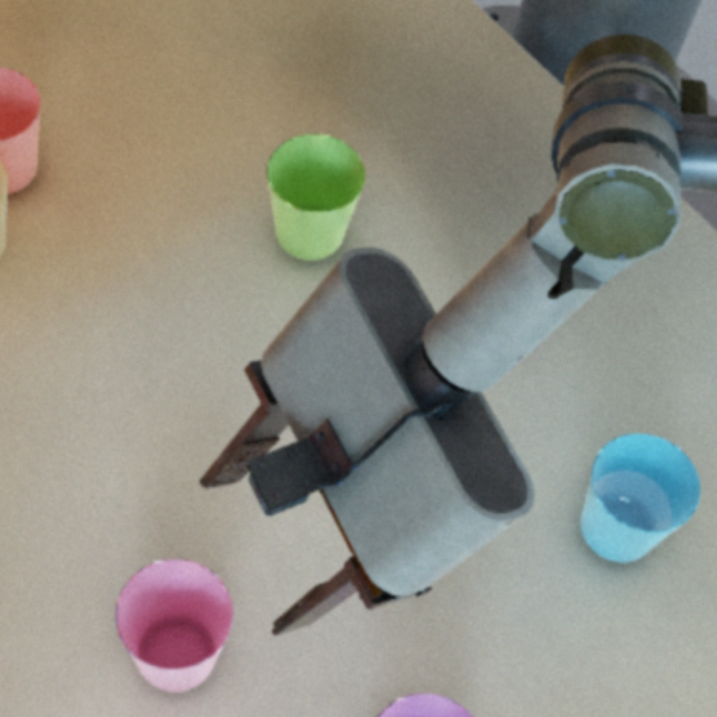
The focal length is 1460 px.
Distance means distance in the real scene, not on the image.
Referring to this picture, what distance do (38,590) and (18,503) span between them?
0.070 m

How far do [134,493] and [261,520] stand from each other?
95mm

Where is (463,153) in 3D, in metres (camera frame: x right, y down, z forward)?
(0.088, -0.173, 1.239)

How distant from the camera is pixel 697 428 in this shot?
1.125 metres

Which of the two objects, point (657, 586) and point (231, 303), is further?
point (231, 303)

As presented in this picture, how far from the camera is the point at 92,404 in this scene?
1.087 m

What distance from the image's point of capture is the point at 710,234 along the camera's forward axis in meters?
1.220

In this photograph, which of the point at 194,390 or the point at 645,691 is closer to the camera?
the point at 645,691

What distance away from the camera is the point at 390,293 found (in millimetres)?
709

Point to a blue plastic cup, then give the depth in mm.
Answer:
(651,468), 1047 mm

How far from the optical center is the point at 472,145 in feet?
4.083

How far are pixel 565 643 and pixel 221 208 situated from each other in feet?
1.453

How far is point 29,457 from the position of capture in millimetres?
1060

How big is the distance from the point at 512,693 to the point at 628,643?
0.093 m

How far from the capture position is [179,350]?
3.665 ft

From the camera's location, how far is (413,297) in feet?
2.352

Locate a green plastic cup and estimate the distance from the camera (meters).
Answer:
[318, 208], 1.189 meters

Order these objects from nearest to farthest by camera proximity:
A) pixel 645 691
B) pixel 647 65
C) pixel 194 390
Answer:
pixel 647 65
pixel 645 691
pixel 194 390

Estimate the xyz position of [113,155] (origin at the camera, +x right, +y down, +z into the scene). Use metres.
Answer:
(-0.203, -0.169, 1.205)

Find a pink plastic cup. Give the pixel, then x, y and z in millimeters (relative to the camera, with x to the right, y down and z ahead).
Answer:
[164, 605], at (-132, 168, 986)
